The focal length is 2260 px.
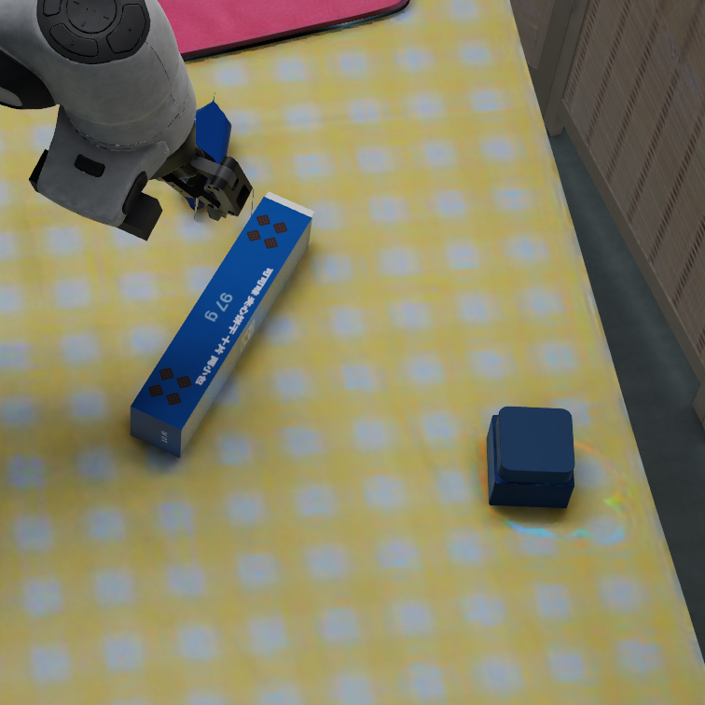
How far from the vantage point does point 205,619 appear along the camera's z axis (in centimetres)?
176.3

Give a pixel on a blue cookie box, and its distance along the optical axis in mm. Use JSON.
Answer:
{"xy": [166, 407], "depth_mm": 1808}

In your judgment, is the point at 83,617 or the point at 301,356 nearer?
the point at 83,617

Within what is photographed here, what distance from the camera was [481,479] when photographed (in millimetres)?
1851

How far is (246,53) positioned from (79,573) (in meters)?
0.549

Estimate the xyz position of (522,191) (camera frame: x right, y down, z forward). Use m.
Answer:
(0.151, -0.143, 2.013)

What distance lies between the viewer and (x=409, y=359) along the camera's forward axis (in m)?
1.908

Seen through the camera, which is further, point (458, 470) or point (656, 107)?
point (656, 107)

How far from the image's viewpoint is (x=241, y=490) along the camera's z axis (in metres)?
1.827

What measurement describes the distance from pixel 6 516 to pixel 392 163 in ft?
1.585

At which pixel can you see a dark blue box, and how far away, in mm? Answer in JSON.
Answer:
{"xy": [526, 455], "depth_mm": 1803}

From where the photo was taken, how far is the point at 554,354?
1.923 m

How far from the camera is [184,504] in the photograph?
5.955ft

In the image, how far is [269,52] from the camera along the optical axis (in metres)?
2.074

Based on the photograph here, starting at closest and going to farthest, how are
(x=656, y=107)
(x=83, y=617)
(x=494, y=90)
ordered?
(x=83, y=617), (x=494, y=90), (x=656, y=107)

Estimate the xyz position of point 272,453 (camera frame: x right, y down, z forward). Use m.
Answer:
(-0.065, 0.083, 1.848)

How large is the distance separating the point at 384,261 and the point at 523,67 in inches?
10.26

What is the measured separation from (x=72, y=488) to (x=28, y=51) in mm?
470

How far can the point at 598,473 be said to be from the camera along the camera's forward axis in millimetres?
1864
